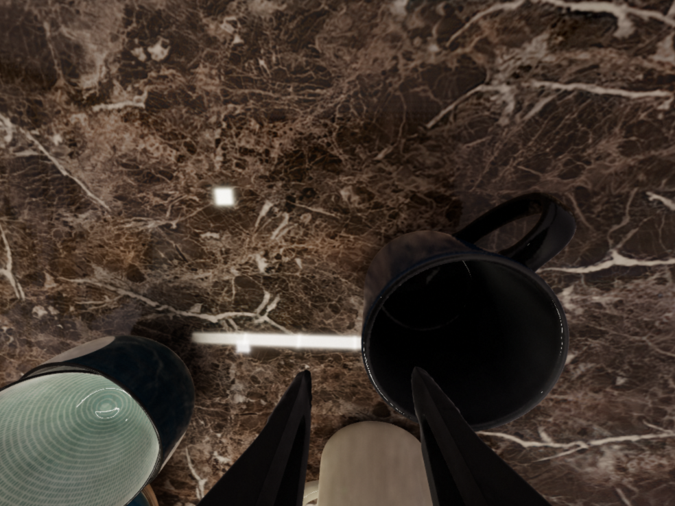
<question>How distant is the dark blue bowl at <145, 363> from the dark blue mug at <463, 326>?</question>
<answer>Best guess: 0.233 m.</answer>
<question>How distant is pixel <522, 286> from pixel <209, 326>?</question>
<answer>Best guess: 0.233 m.</answer>
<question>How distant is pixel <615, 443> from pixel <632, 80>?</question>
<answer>Best guess: 0.283 m.</answer>
